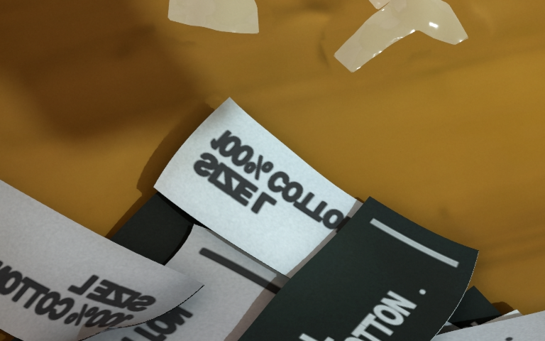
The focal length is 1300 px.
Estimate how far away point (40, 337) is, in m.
0.393
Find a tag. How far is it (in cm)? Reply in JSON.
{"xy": [233, 199], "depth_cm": 41.5}
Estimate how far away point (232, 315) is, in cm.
39.3
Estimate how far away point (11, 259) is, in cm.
41.4
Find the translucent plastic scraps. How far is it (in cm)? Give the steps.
Pixel: (402, 24)
Edges: (347, 39), (453, 11)
Size in pixels = sqrt((453 - 347)^2 + (39 - 11)^2) = 110 px
Real size ≈ 3.9 cm
Depth = focal length * real size / size in pixels = 1300 * 3.9 / 110 = 46.1 cm
